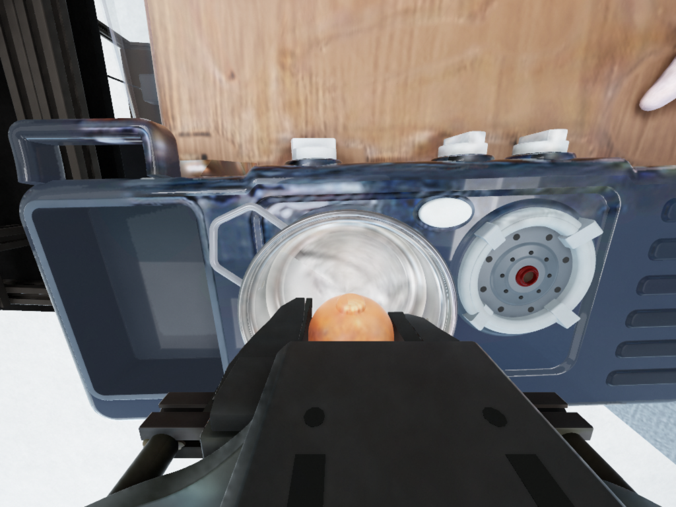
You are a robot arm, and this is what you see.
Operator: Depth estimate for the white stove button near [429, 210], please. I need it in centimetres. Tell me briefly.
Robot: Close to 14.0 cm.
Operator: Determine the additional camera distance of point [58, 103] over point [100, 144]. I need it in centimetres. Tell me briefly.
Robot: Around 5.1 cm, I think.
Operator: What's the distance to point [476, 59] from the camera position? I need it in centimetres. Answer in a sentence.
Robot: It's 15.8 cm away.
Operator: Determine whether point [515, 380] or point [543, 233] is closer to the camera. Answer in a sentence.
Robot: Point [543, 233] is nearer.
